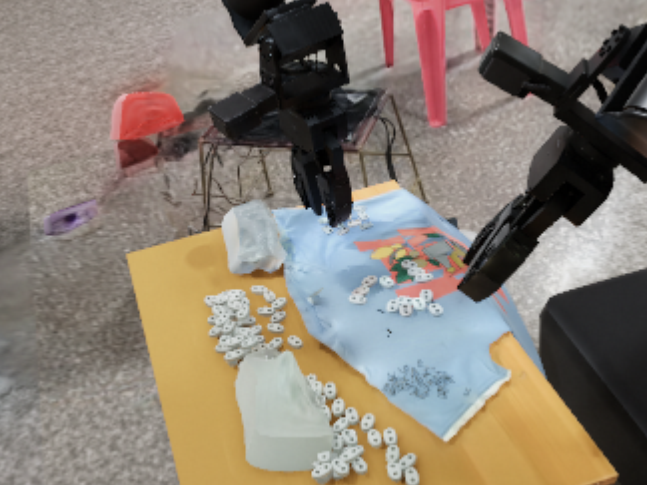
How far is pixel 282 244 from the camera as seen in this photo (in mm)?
1215

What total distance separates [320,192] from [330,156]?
0.072m

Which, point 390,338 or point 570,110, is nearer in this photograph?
point 570,110

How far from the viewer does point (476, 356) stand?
1005mm

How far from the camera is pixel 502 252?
2.639 feet

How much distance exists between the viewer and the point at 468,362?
999 mm

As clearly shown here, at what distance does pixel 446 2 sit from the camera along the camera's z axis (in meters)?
2.427

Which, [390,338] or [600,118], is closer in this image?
[600,118]

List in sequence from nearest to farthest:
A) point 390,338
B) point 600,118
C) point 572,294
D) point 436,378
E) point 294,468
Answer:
point 600,118
point 294,468
point 436,378
point 390,338
point 572,294

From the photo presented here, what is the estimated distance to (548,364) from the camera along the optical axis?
1.526 meters

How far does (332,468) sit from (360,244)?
0.386 m

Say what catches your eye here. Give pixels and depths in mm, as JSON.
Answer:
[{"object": "rack", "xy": [386, 90], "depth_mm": 1992}, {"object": "translucent plastic bag", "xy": [262, 250], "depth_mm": 1176}]

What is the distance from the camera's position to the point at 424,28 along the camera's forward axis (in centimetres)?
240.4

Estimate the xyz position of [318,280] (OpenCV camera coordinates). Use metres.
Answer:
(-0.006, 0.048, 1.154)

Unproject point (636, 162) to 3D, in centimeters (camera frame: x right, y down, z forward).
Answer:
(26.0, -6.6, 76.0)

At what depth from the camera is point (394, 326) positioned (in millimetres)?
1063

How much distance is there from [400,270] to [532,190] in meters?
0.394

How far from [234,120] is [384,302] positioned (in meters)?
0.279
